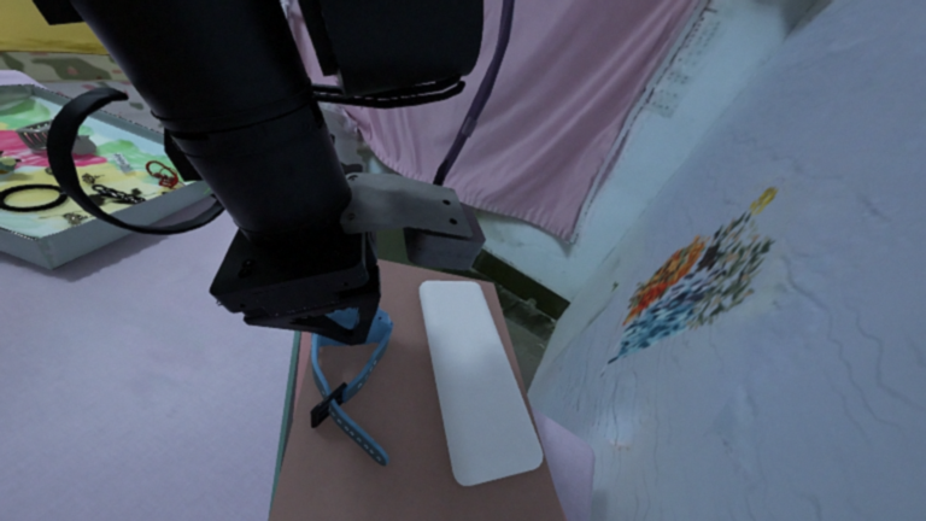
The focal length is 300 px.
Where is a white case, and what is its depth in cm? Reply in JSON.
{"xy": [469, 355], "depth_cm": 25.9}
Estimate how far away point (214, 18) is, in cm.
8.9
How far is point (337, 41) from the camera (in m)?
0.10
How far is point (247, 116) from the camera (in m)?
0.11
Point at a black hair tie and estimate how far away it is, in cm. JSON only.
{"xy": [52, 205], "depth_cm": 37.5}
